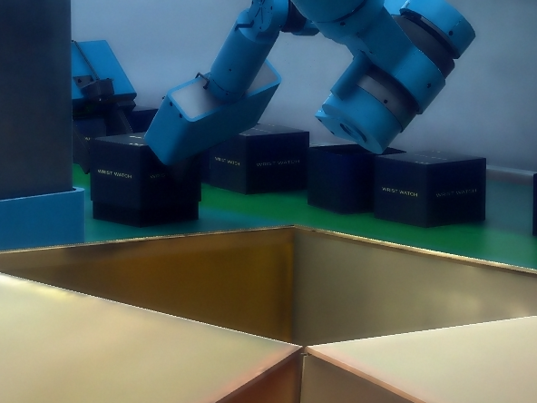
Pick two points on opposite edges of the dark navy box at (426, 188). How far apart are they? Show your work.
True size ≈ 12.9 cm
Edge pixels: (374, 188), (486, 188)
Apparent size = 486 - 374 = 112 px
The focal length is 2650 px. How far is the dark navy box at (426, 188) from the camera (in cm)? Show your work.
Distance from the camera = focal length × true size / apparent size = 2650 × 12.9 / 112 = 305.2 cm
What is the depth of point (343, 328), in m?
2.516
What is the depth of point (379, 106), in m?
2.500
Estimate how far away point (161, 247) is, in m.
2.466
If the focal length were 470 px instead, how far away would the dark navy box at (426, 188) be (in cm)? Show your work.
Distance from the camera = focal length × true size / apparent size = 470 × 12.9 / 112 = 54.1 cm
